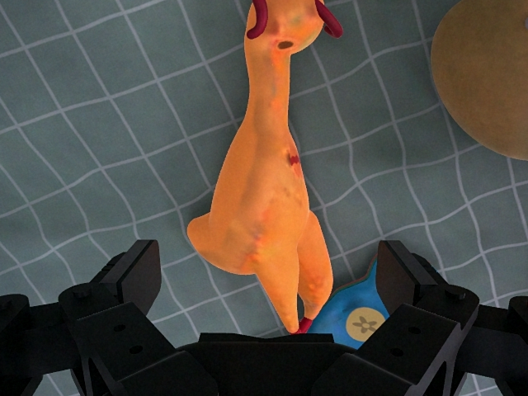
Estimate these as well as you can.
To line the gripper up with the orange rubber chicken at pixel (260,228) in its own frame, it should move 6 mm left and 26 mm down.
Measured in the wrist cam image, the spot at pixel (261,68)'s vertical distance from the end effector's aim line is 79 mm up.
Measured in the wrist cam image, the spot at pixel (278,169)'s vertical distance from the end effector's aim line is 13 mm up.
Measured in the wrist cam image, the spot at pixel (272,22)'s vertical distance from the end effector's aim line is 106 mm up.
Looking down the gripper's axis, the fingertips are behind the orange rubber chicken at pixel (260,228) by 101 mm.
